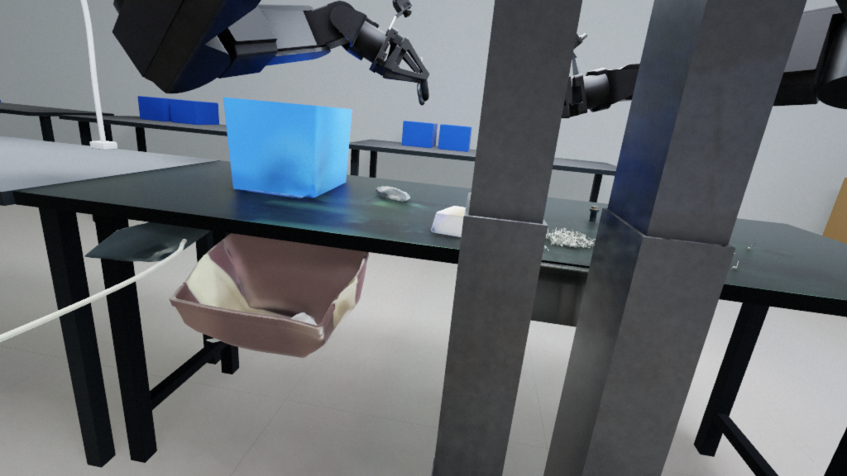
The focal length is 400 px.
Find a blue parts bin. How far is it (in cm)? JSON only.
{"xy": [293, 138], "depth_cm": 81.6}
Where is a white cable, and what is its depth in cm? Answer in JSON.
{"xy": [59, 312], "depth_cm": 44.9}
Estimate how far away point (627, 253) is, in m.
0.229
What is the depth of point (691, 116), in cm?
19.5
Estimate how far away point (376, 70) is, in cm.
78.0
